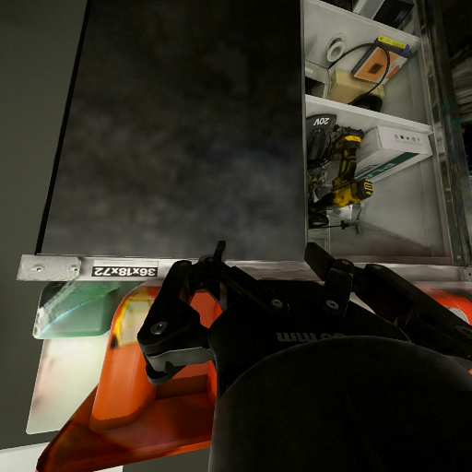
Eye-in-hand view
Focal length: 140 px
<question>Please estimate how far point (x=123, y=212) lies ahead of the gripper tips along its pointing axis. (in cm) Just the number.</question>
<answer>6.2</answer>
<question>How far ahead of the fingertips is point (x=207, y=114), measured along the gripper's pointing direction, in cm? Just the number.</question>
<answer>17.1</answer>
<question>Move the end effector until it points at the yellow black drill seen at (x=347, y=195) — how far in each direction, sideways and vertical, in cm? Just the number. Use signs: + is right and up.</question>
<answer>28.3, 2.6</answer>
